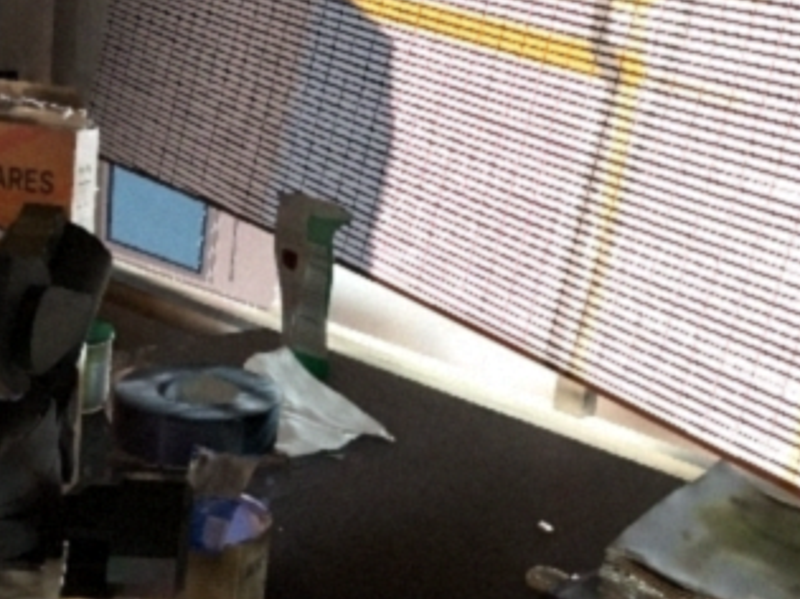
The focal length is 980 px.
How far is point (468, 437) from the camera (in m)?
1.01
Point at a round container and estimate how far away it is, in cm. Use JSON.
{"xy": [242, 422], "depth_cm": 86.2}
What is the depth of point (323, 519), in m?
0.79
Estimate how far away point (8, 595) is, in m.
0.63
